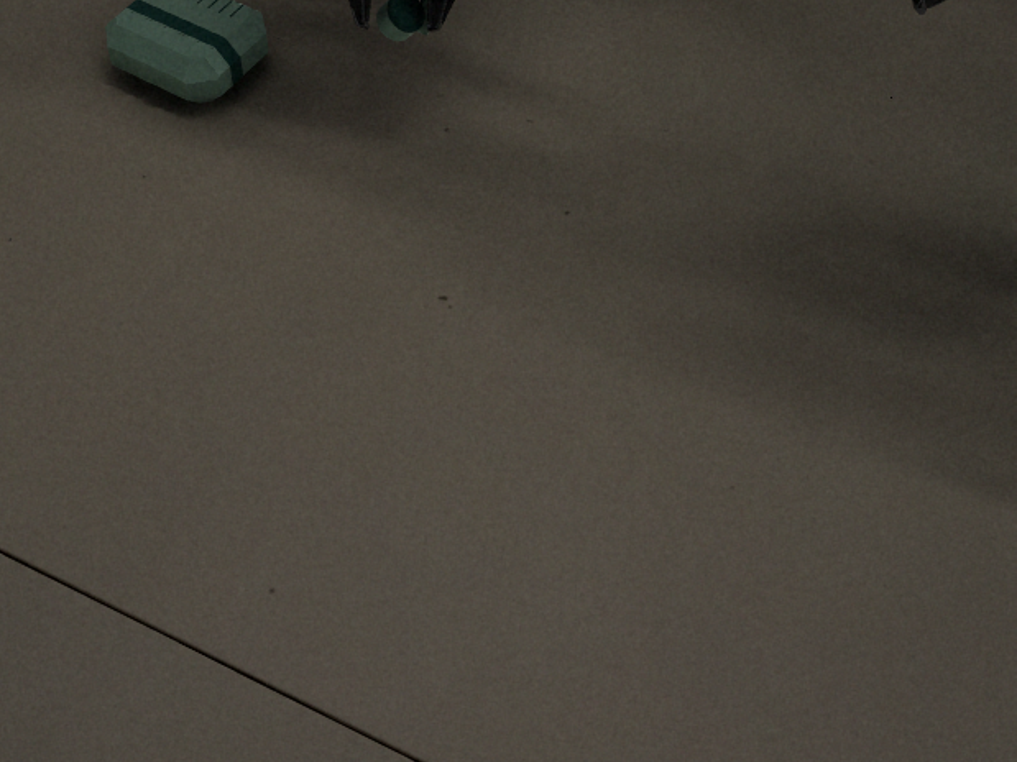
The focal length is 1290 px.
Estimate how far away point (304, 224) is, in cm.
43.8
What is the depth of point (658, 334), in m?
0.406
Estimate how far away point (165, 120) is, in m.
0.471
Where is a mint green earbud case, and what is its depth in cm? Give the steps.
Position in the image: (214, 50)
Opposite edges: (120, 11), (251, 67)
Apparent size = √((251 - 120)² + (67 - 11)²) = 142 px
Actual size ≈ 5.3 cm
Depth = focal length × actual size / apparent size = 1290 × 5.3 / 142 = 48.1 cm
